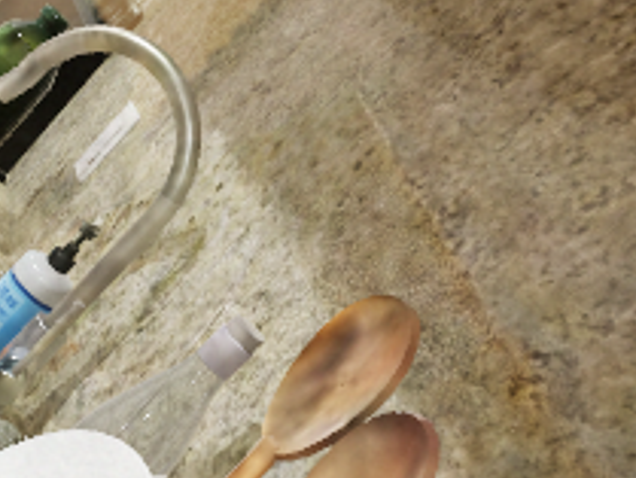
which is deeper the wooden spoon at [360, 357] or the surface at [500, 105]

surface at [500, 105]

please estimate depth for the surface at [518, 309]
(Unit: cm) Leave out the unit.

54.2

How far does the camera sit from the surface at [120, 144]? (Unit: cm) Leave out the unit.

114.4

